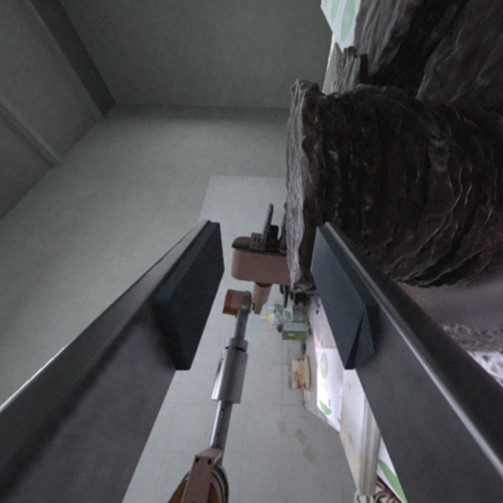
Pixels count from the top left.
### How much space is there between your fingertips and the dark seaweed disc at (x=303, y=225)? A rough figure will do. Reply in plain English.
The gap from the gripper tips to the dark seaweed disc at (x=303, y=225) is around 6 cm.

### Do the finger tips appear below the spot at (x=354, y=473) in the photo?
No.

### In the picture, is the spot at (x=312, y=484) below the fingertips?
Yes.

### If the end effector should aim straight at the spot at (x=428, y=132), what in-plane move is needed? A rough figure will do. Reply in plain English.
The lateral and vertical move bringing the gripper in line with the spot at (x=428, y=132) is 11 cm to the right and 4 cm up.

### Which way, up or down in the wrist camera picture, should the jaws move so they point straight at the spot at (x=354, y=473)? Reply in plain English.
For pointing at the spot at (x=354, y=473), the required shift in the wrist image is down.

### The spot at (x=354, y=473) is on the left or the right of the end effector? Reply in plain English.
Relative to the gripper, the spot at (x=354, y=473) is on the right.

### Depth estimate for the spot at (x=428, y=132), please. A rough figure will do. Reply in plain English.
The camera is separated from the spot at (x=428, y=132) by 14 cm.

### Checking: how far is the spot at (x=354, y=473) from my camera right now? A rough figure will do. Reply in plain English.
The spot at (x=354, y=473) has a depth from the camera of 31 cm.

